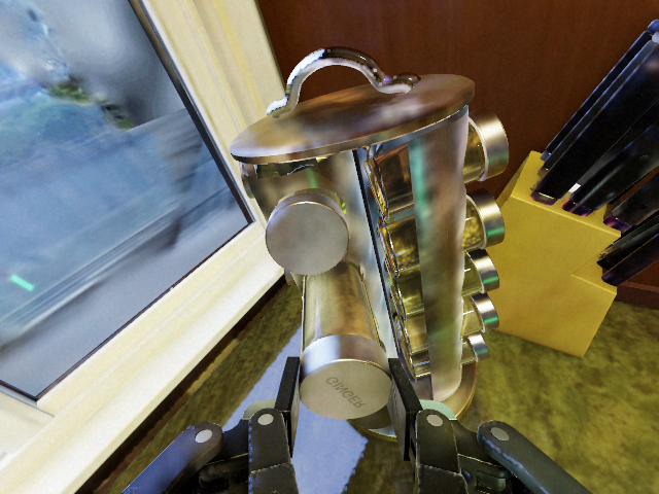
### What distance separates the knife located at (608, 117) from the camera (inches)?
7.8 in.

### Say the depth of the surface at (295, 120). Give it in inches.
8.2 in.

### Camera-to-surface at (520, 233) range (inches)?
10.9 in.

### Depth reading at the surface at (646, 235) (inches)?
9.6 in.

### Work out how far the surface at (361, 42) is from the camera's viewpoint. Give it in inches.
14.2 in.

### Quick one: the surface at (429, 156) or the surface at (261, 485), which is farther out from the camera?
The surface at (429, 156).

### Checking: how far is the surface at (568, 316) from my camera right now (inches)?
12.1 in.

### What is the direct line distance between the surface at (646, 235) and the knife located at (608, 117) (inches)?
4.8 in.

